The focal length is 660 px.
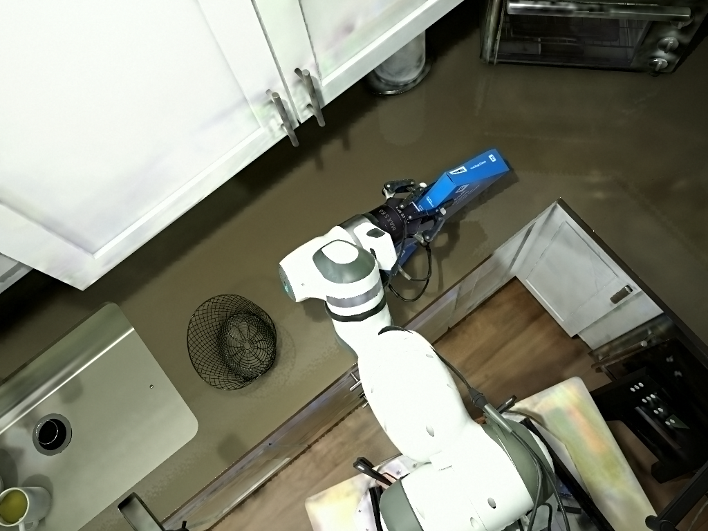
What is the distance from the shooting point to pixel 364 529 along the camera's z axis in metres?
1.45

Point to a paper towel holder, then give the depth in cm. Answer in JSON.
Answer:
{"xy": [376, 83], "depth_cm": 160.4}

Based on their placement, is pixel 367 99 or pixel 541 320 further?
pixel 541 320

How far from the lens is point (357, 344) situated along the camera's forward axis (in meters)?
1.06

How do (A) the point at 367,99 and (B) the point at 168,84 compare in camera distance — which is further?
(A) the point at 367,99

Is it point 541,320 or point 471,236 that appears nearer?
point 471,236

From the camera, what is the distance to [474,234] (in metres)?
1.50

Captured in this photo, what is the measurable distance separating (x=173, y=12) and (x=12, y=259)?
0.42 meters

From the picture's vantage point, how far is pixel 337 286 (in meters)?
1.02

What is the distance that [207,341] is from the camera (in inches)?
58.72

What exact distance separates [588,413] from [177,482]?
91.0 cm

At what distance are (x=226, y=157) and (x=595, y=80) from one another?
3.161ft

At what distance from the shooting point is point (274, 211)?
155.8 cm

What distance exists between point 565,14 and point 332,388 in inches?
37.54

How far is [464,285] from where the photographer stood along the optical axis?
1.66 metres

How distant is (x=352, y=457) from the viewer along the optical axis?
7.469 feet

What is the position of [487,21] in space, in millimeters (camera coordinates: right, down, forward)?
(291, -533, 1448)

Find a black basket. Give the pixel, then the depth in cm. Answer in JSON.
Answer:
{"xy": [262, 322], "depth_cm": 148.3}

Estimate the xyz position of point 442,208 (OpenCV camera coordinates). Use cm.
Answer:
(16.3, -10.5, 121.7)

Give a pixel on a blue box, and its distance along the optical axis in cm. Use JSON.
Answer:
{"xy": [471, 179], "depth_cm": 121.0}

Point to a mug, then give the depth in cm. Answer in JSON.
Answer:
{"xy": [26, 498], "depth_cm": 157.7}
